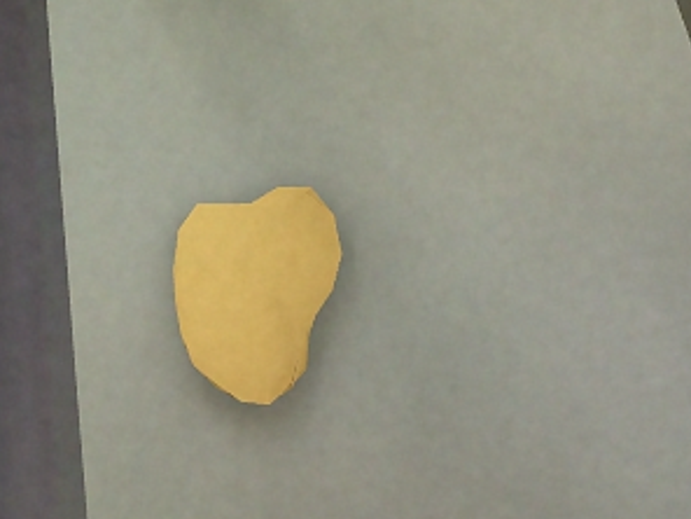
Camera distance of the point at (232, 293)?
Roughly 61.0 centimeters.

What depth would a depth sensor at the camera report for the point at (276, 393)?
Around 59.2 centimeters.

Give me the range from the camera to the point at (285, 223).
Approximately 63.3 centimeters.

